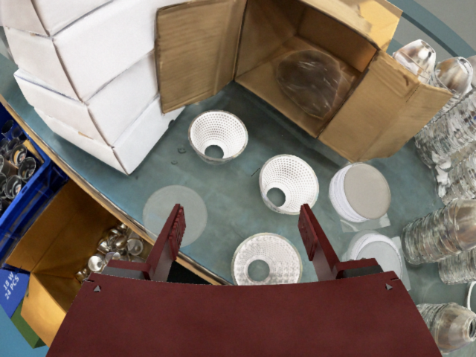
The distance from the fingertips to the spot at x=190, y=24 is twenty centimetres.
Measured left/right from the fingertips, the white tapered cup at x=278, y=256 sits five centimetres right.
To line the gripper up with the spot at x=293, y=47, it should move twelve centimetres right and seventeen centimetres up.
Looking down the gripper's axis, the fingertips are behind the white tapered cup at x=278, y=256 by five centimetres.
